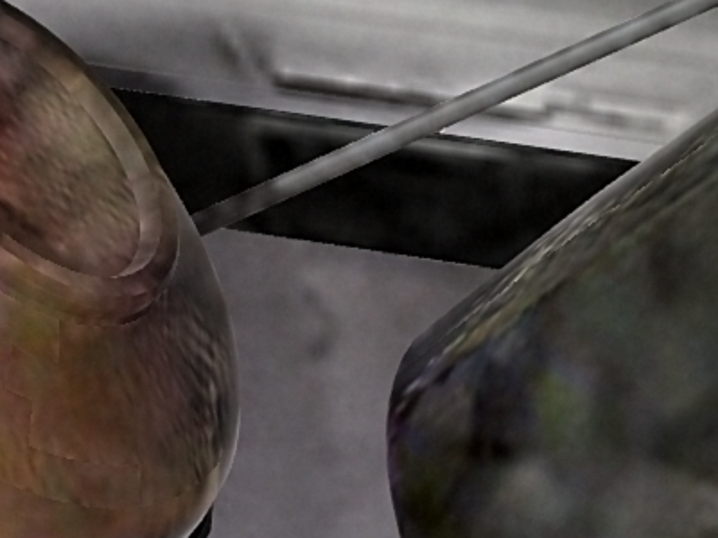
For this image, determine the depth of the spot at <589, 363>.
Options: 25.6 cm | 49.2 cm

25.6 cm

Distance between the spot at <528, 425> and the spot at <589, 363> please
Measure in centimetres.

0.8 cm

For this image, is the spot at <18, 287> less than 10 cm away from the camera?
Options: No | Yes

No

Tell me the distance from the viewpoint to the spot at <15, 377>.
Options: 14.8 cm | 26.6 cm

26.6 cm

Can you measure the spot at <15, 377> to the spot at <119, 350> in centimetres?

1.5 cm

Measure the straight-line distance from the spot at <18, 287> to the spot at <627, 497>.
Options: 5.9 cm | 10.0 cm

5.9 cm

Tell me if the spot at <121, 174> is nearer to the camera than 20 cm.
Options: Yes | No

No

